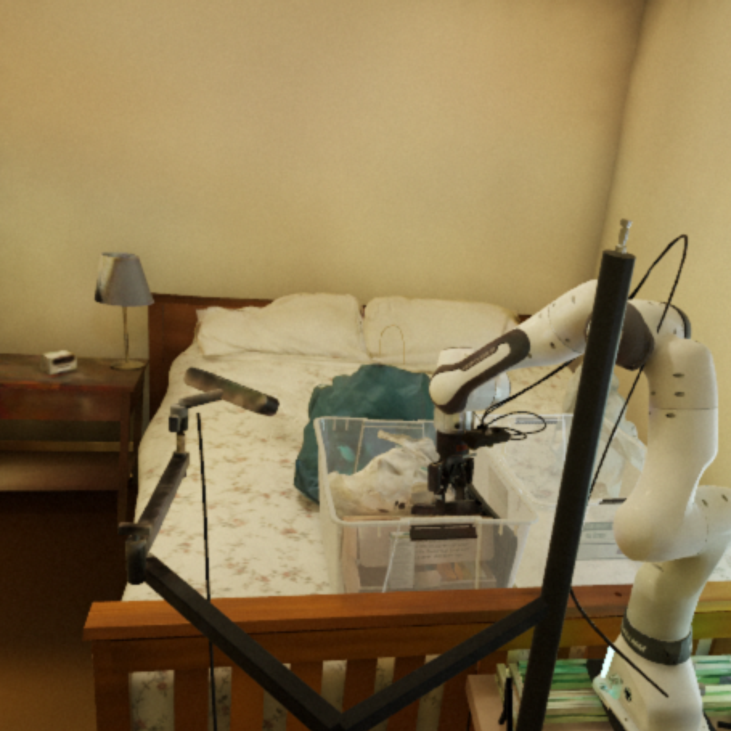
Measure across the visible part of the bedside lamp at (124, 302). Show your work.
True span ≈ 48.2 cm
Endpoints: (124, 252), (124, 371)
Apparent span = 371 - 252 = 119 px
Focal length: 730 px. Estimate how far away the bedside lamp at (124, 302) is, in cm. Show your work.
Distance from the camera = focal length · true span / apparent span = 730 · 48.2 / 119 = 295.7 cm
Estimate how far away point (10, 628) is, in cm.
237.6
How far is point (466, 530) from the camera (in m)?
1.326
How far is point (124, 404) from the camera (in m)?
2.861
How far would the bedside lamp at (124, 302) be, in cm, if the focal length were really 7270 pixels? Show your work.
Distance from the camera = focal length · true span / apparent span = 7270 · 48.2 / 119 = 2944.7 cm
